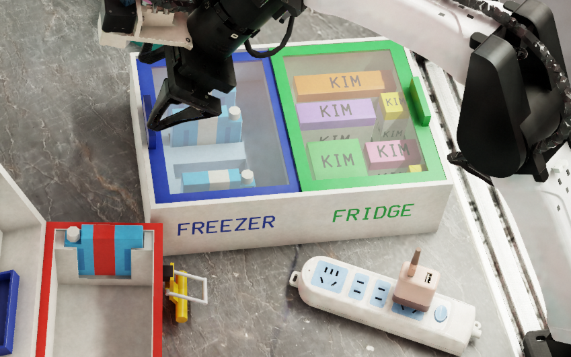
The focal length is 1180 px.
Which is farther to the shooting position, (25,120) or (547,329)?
(25,120)

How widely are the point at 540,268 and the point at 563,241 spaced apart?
48mm

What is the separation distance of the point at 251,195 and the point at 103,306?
196 mm

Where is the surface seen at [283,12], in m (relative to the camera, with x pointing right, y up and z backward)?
(-0.002, 0.160, -1.138)

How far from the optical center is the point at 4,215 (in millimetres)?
1189

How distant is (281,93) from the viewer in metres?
1.344

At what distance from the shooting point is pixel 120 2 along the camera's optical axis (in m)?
1.134

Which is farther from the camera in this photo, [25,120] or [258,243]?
[25,120]

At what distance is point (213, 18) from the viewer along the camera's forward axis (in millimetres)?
1148

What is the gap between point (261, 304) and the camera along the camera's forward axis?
1.276m

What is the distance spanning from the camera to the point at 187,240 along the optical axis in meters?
1.284

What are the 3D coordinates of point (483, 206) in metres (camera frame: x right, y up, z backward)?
(0.232, -0.033, -1.393)

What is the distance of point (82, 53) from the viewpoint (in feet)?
4.835

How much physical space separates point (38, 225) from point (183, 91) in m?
0.210

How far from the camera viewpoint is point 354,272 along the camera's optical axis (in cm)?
127.8

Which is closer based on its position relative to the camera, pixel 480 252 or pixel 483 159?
pixel 483 159

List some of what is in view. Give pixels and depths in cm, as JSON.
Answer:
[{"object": "white power strip", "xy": [337, 295], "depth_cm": 125.8}, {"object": "ice pack", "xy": [99, 248], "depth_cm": 121.2}, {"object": "pink plug", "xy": [414, 295], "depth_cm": 123.6}]

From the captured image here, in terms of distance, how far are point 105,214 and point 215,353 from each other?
214mm
